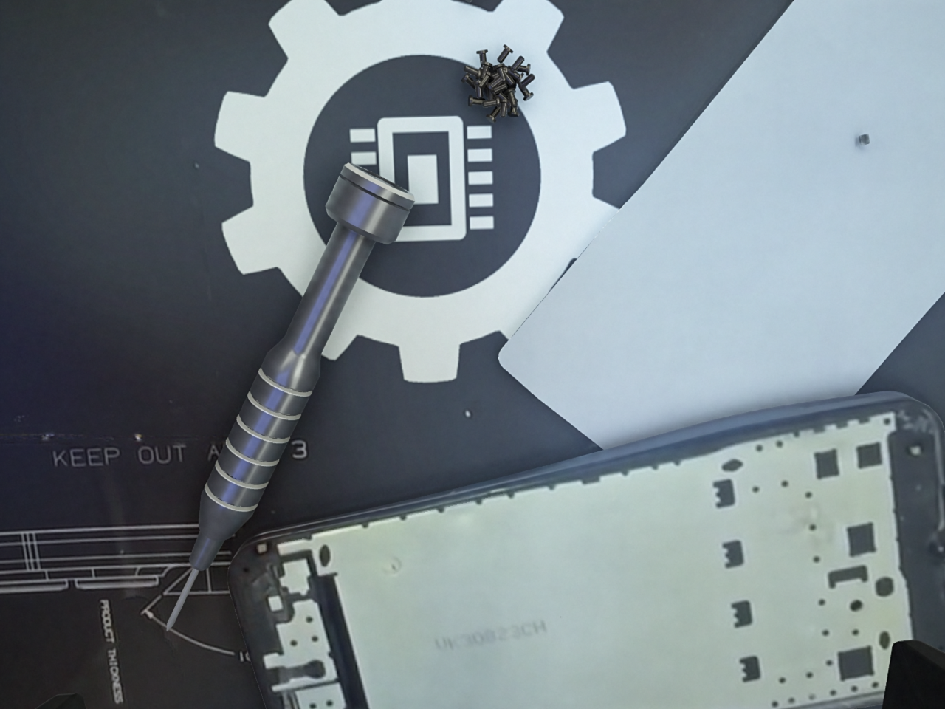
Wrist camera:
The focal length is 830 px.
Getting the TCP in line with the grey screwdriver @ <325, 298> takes 0.030 m left and 0.026 m up.
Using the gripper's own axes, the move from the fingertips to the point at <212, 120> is 0.055 m left, 0.060 m up and 0.104 m forward.
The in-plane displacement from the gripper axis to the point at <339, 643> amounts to 0.031 m left and 0.054 m down.
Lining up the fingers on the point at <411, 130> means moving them 0.013 m left and 0.058 m up.
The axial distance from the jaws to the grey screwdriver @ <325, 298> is 0.085 m.
